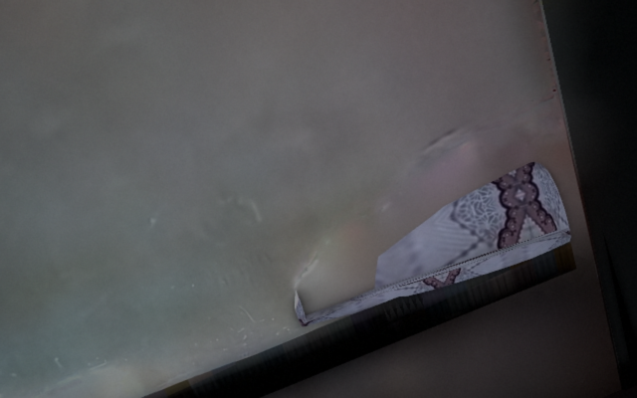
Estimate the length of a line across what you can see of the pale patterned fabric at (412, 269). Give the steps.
True size ≈ 64.7 cm
Edges: (301, 325), (560, 196)
Apparent size = √((560 - 301)² + (325 - 196)²) = 289 px
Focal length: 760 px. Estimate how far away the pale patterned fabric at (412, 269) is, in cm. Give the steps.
Distance from the camera = focal length × true size / apparent size = 760 × 64.7 / 289 = 170.1 cm
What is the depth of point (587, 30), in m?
1.613
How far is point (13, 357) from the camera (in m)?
1.595
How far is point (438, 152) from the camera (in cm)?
164.1
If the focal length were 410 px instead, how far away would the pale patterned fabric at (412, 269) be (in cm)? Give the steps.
Distance from the camera = focal length × true size / apparent size = 410 × 64.7 / 289 = 91.8 cm
